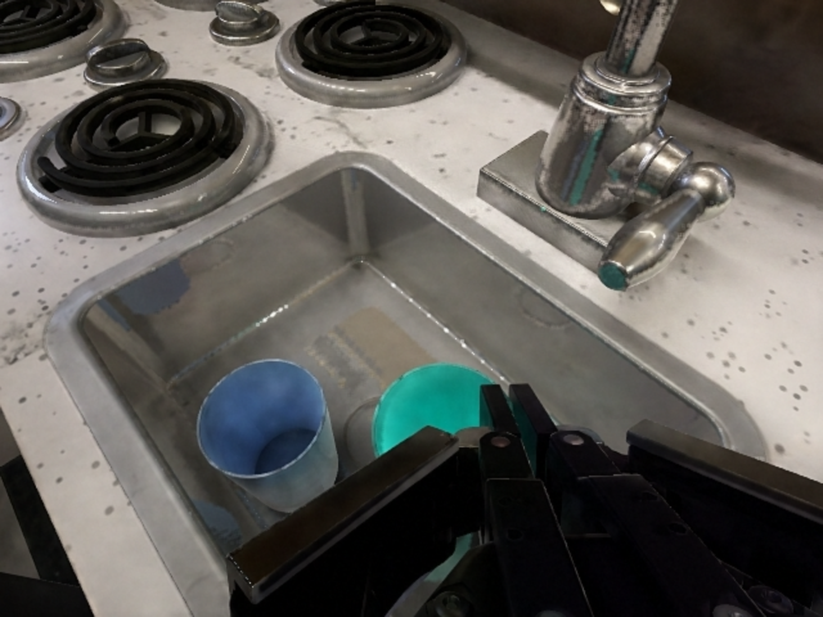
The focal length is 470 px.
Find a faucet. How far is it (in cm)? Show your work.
Position in the image: (641, 43)
Endpoints: (614, 26), (664, 43)
Apparent size = sqrt((664 - 614)^2 + (43 - 26)^2) = 53 px
Actual size: about 1.8 cm
Depth = focal length * actual size / apparent size = 470 * 1.8 / 53 = 16.0 cm
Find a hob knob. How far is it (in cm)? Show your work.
Position in the image: (111, 61)
Endpoints: (114, 39), (122, 77)
Apparent size = sqrt((122 - 114)^2 + (77 - 39)^2) = 39 px
Actual size: about 2.5 cm
Depth = focal length * actual size / apparent size = 470 * 2.5 / 39 = 30.1 cm
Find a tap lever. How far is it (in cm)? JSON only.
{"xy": [660, 229], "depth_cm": 16.4}
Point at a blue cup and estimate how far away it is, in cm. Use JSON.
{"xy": [237, 432], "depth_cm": 21.1}
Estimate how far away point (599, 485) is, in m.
0.10
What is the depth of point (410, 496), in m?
0.10
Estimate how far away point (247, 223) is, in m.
0.24
